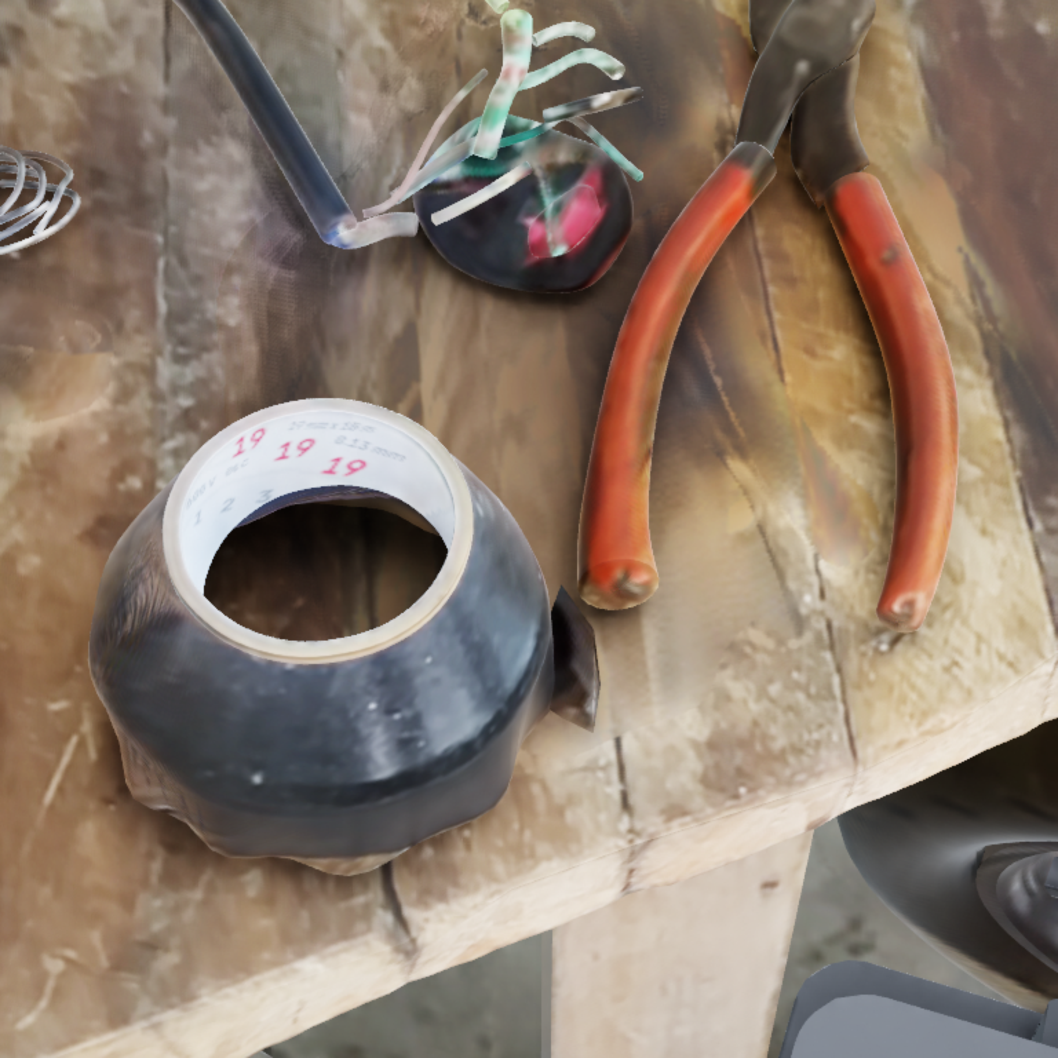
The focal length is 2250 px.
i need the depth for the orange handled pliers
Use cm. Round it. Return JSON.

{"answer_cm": 41}

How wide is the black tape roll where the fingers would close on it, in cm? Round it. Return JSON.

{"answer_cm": 8}

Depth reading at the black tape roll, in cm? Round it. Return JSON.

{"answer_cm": 36}

